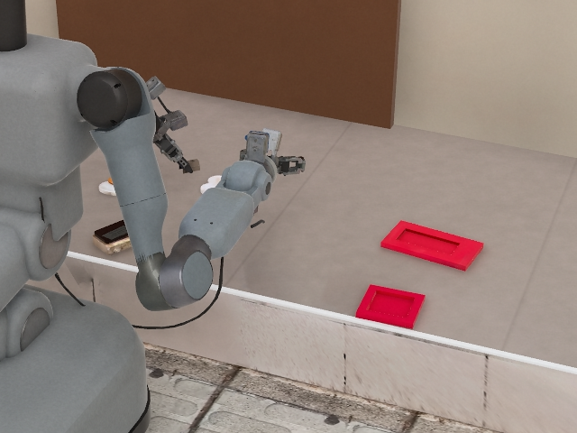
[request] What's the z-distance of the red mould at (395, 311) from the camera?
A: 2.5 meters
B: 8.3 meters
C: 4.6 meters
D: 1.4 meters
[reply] A
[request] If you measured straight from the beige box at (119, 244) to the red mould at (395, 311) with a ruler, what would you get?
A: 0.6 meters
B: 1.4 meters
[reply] A
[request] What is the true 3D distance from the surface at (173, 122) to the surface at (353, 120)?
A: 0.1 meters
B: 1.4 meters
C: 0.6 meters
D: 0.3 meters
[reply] C
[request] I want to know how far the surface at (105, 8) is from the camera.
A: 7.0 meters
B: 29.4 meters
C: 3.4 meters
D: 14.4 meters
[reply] C
